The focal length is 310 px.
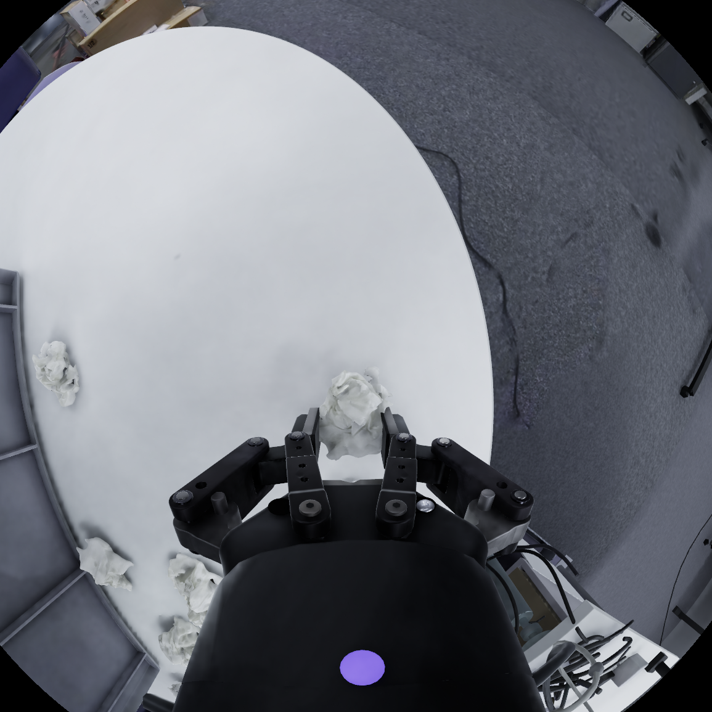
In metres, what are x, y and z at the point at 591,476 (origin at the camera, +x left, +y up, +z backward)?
(-0.995, -0.504, -0.976)

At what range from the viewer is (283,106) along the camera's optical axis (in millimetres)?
213

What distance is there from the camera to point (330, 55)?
931mm

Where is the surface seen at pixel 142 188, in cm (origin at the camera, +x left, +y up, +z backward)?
(19.8, 15.7, -21.3)

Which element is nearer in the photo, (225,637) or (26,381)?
(225,637)

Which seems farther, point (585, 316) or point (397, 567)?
point (585, 316)

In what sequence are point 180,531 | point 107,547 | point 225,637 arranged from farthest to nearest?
point 107,547 > point 180,531 > point 225,637

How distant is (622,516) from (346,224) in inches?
69.97

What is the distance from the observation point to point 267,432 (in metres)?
0.220

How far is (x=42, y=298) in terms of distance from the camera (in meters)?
0.212

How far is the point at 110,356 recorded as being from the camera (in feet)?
0.709

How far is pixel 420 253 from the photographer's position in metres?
0.219

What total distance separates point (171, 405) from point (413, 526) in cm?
21.3

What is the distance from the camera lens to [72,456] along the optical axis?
0.712 ft

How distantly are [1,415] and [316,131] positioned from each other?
433 mm

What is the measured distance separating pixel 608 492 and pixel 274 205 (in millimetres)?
1602

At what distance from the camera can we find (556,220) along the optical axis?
37.76 inches
